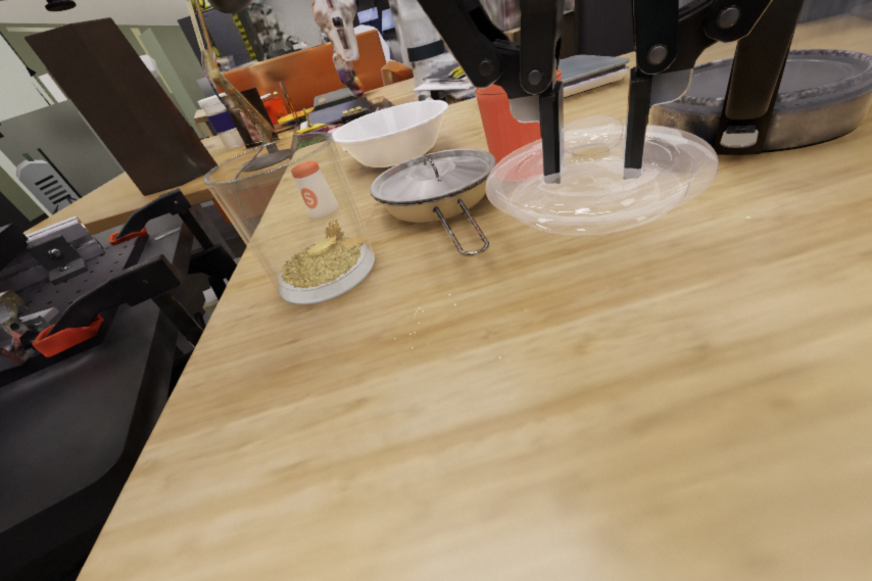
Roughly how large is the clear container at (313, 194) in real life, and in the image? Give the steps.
Real size ≈ 12.6 cm
Edges: (263, 145), (319, 303)
Size in pixels = √((319 - 263)² + (303 - 145)²) = 168 px
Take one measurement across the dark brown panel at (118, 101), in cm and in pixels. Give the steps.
Real size ≈ 19.5 cm
Edges: (89, 124), (153, 76)
Size in pixels = √((153 - 89)² + (124 - 76)²) = 80 px
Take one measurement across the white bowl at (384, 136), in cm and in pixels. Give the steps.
Real size ≈ 12.4 cm
Edges: (347, 151), (442, 119)
Size in pixels = √((442 - 347)² + (151 - 119)²) = 100 px
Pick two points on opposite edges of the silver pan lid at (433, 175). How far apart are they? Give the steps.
Real size ≈ 11.9 cm
Edges: (369, 192), (496, 160)
Size in pixels = √((496 - 369)² + (192 - 160)²) = 131 px
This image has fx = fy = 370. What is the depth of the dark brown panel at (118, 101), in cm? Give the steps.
Distance from the camera = focal length × real size / size in pixels = 370 × 19.5 / 80 = 90.2 cm
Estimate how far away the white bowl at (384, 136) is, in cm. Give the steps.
Distance from the camera = focal length × real size / size in pixels = 370 × 12.4 / 100 = 45.9 cm
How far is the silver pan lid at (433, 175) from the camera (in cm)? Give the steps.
Distance from the camera = focal length × real size / size in pixels = 370 × 11.9 / 131 = 33.6 cm
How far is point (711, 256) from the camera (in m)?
0.219
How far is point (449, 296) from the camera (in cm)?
24.5
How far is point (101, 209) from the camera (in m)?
1.031
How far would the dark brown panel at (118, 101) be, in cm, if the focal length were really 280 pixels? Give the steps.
Distance from the camera = focal length × real size / size in pixels = 280 × 19.5 / 80 = 68.2 cm
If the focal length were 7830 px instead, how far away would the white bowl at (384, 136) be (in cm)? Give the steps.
Distance from the camera = focal length × real size / size in pixels = 7830 × 12.4 / 100 = 970.9 cm
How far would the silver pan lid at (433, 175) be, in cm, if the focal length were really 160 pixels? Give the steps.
Distance from the camera = focal length × real size / size in pixels = 160 × 11.9 / 131 = 14.5 cm
